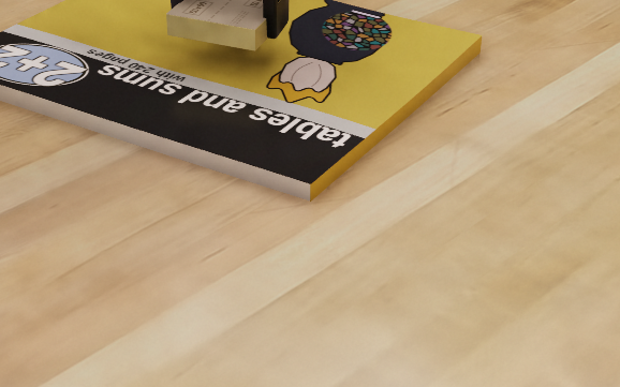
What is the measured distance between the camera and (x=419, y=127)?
1.980ft

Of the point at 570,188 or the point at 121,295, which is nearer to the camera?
the point at 121,295

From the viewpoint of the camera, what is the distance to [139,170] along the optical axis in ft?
1.839

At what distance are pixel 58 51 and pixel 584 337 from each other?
333 millimetres

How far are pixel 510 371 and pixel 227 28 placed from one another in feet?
0.839

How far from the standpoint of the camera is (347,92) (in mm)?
611

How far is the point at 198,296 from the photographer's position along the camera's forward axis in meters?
0.477

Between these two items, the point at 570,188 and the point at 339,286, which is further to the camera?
the point at 570,188

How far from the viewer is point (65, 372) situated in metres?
0.435

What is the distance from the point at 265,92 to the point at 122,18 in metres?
0.124

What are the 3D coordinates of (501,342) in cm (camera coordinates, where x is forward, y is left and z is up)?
(45.5, -7.4, -5.8)

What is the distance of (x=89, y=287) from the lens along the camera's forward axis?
1.576 ft

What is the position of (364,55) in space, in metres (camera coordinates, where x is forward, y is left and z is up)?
(0.651, -0.030, 0.075)

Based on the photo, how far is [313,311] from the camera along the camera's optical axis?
470 millimetres

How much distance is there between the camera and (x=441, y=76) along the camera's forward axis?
63.7 cm

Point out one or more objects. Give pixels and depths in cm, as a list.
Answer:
- yellow paperback book (85,51): 64.7 cm

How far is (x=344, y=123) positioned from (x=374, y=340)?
15.7 cm
